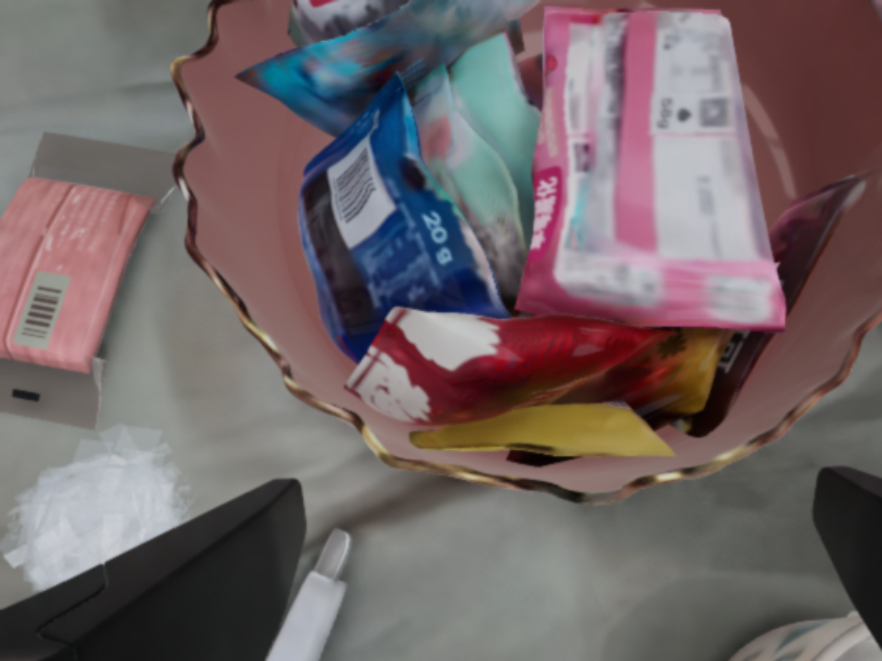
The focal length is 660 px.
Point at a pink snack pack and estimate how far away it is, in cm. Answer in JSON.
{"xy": [607, 205], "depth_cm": 19.1}
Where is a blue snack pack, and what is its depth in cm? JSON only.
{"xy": [377, 258], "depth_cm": 21.0}
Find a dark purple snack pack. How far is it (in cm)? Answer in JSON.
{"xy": [818, 222], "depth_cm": 21.2}
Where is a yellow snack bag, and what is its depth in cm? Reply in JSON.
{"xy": [570, 436], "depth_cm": 18.8}
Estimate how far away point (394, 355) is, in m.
0.177
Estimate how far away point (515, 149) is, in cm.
21.8
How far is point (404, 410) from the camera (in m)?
0.194
